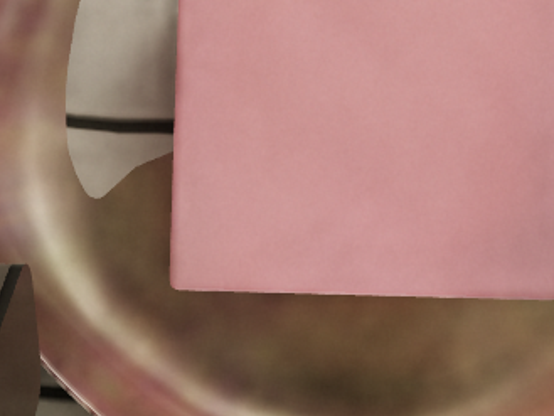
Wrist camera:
more distant of the surface at column 541, row 389 / the pink cube @ column 391, row 174: surface at column 541, row 389
the surface at column 83, row 304 depth (millimetres): 183
the surface at column 263, row 383 camera depth (millimetres): 185
